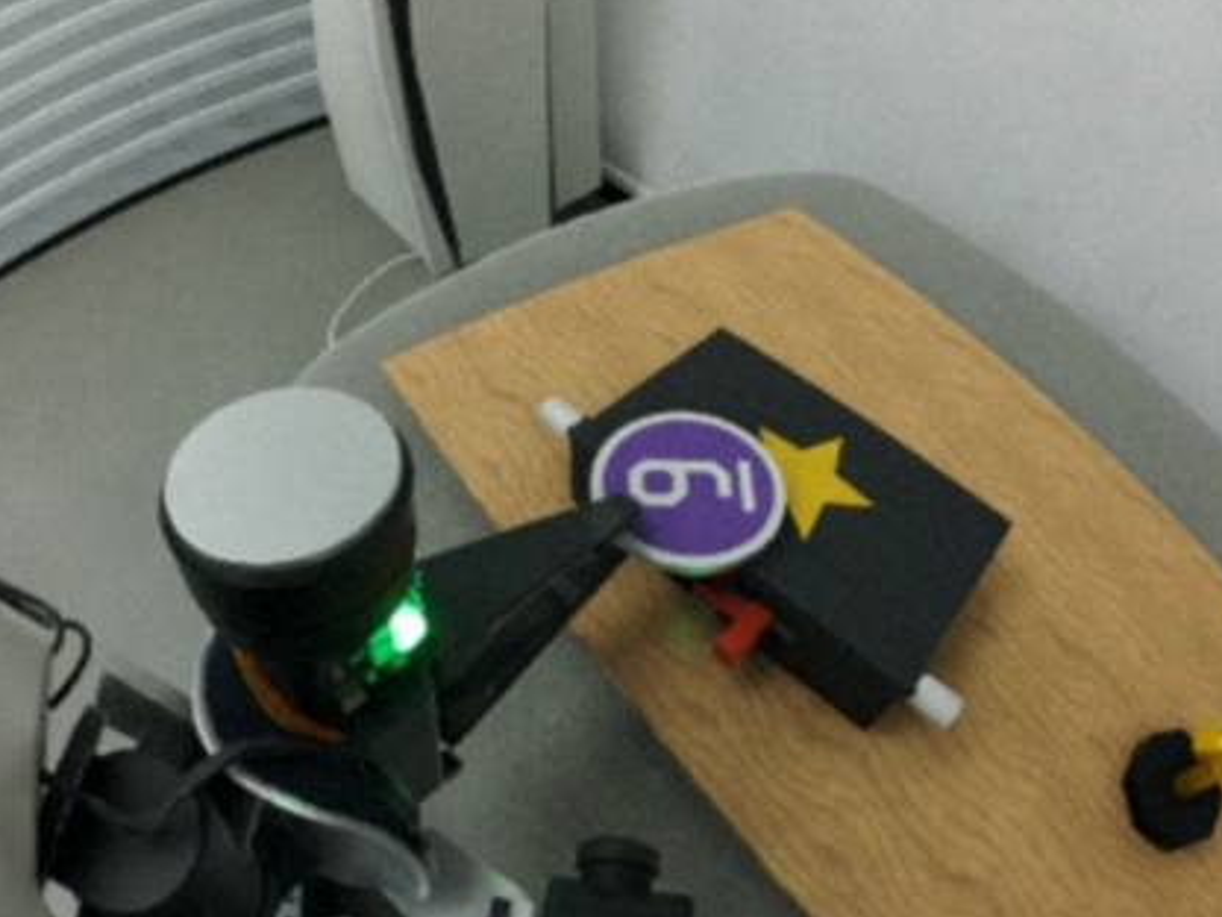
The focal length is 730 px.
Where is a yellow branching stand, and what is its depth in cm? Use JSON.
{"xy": [1194, 795], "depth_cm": 20.7}
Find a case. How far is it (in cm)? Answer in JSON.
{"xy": [870, 601], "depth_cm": 21.4}
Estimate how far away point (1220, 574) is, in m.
0.279
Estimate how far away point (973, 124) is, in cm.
53.1
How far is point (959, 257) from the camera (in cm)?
44.3
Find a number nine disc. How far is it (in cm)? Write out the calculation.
Position in the image: (703, 471)
Endpoints: (591, 493), (784, 493)
Span in pixels = 784 − 591 = 193 px
True span ≈ 6.1 cm
Depth = focal length × true span ÷ span in pixels = 730 × 6.1 ÷ 193 = 23.1 cm
